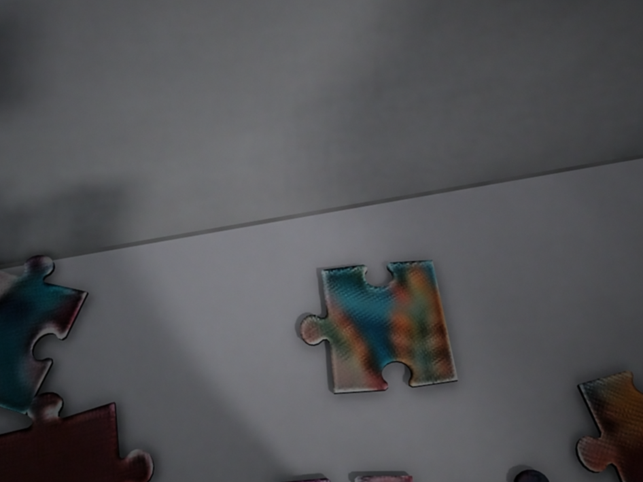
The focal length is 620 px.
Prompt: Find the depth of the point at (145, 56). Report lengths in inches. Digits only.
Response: 7

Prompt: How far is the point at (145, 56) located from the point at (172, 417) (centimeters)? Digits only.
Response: 12

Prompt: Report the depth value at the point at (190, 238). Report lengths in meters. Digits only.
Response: 0.24

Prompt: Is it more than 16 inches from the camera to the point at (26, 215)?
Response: Nope.

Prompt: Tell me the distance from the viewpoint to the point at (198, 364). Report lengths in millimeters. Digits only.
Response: 219

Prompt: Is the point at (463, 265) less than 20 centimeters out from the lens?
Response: Nope.

